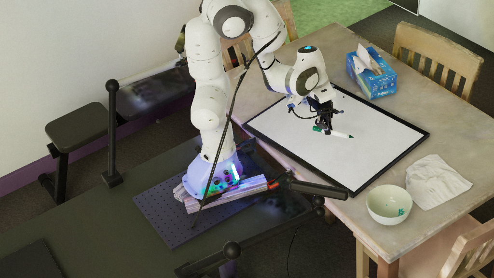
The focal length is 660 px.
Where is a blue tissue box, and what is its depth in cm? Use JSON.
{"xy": [373, 88], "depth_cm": 264.9}
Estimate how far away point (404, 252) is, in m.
2.112
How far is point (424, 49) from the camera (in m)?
2.802
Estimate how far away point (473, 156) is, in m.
2.384
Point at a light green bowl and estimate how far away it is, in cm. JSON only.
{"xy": [389, 209], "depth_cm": 222.6}
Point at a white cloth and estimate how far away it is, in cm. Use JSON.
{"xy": [435, 184], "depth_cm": 229.1}
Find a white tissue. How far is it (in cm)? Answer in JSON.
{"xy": [364, 55], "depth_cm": 270.1}
